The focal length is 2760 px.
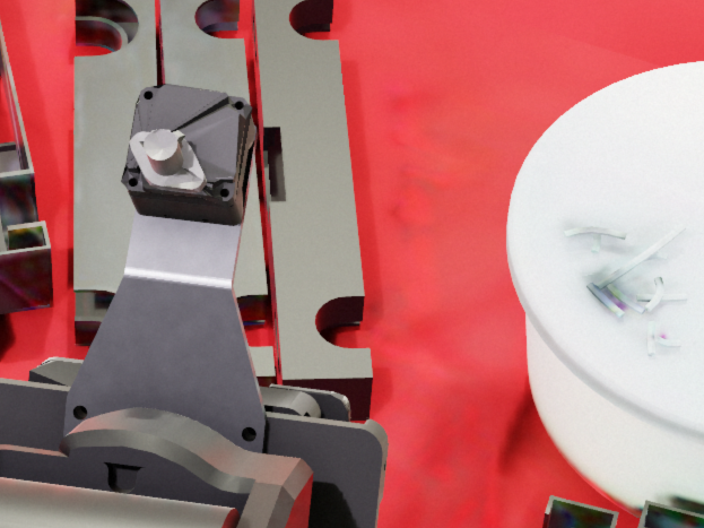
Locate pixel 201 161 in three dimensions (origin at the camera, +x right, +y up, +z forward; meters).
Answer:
(-0.034, 0.023, 0.620)

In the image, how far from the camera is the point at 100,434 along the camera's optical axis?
594 millimetres

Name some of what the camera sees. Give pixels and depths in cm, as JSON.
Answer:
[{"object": "black housing", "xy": [199, 51], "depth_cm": 97.4}]

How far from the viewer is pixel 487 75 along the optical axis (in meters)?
1.005

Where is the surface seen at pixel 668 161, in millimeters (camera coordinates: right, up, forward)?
(100, 33, 881)

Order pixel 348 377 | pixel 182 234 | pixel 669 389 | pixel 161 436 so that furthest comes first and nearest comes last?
pixel 348 377
pixel 669 389
pixel 182 234
pixel 161 436

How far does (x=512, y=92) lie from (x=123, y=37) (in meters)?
0.141

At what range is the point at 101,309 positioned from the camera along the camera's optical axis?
916 mm

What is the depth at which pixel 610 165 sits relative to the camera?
2.881 ft

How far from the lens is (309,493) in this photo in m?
0.614

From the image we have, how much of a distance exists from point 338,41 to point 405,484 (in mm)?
184

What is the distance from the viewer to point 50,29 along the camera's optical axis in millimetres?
1010

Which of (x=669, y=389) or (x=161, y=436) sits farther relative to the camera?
(x=669, y=389)

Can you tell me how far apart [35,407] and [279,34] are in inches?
14.16

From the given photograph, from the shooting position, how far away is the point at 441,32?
40.15 inches

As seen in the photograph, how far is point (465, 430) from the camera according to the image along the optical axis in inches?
35.09

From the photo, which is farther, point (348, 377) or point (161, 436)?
point (348, 377)

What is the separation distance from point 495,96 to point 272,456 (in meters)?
0.402
